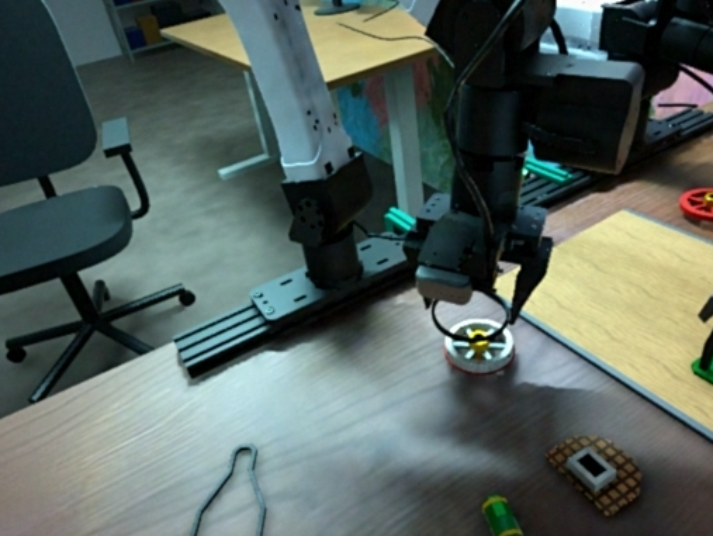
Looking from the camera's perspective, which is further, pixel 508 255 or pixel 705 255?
pixel 705 255

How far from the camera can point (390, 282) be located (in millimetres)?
672

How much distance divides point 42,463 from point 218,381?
6.89 inches

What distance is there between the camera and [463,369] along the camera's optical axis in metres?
0.53

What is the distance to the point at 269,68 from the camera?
50.7 centimetres

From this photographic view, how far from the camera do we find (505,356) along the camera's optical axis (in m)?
0.52

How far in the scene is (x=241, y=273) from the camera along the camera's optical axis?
2.16 m

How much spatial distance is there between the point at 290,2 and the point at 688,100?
1.22 meters

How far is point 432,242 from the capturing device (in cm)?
42.0

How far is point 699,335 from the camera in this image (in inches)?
20.74

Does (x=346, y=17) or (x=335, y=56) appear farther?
(x=346, y=17)

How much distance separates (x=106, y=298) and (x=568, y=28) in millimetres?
1876

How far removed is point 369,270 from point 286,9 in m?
0.29

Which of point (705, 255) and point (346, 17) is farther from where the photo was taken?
point (346, 17)

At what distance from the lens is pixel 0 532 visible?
468 millimetres

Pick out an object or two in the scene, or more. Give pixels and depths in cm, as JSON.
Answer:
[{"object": "green pointed cylinder", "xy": [499, 511], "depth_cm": 40.0}, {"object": "red wheel", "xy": [710, 199], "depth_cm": 68.3}, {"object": "checkered floor panel", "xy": [598, 456], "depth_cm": 43.1}, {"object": "white wheel", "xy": [470, 362], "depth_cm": 52.2}]

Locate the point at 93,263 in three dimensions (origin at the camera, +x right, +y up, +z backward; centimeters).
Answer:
(-71.6, 1.1, -150.4)

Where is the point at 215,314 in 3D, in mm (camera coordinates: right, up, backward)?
(-500, -165, -1962)
